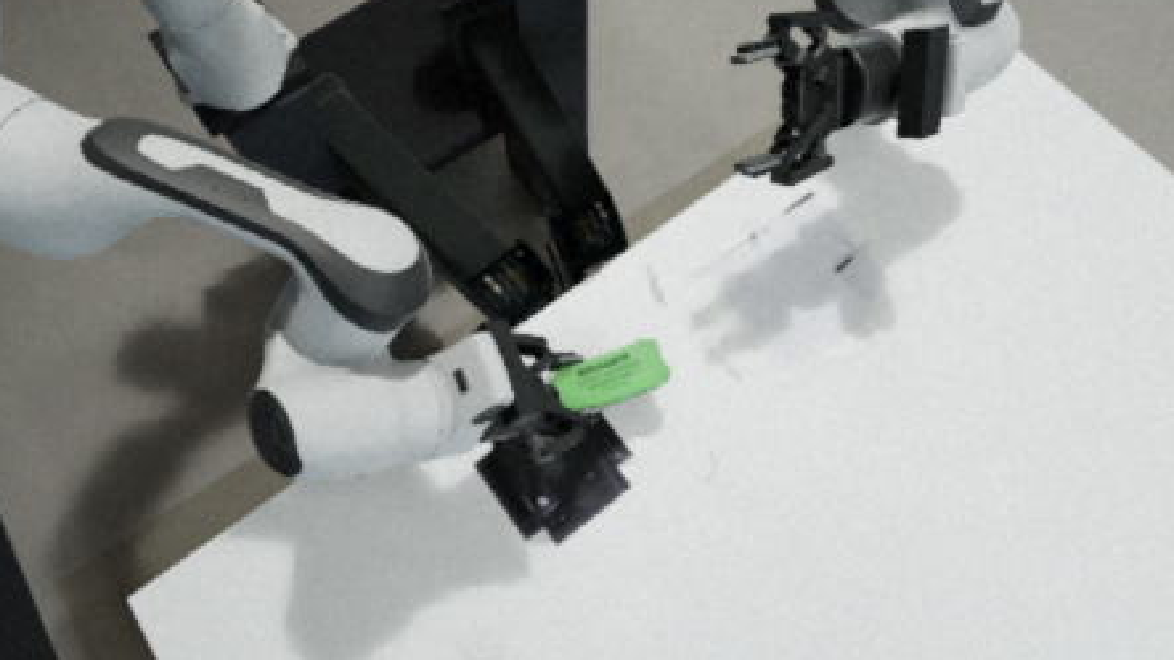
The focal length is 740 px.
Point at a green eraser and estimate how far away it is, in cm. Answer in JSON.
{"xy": [621, 364], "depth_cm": 78.1}
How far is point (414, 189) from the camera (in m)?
1.166
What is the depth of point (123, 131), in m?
0.518
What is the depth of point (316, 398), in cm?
54.8
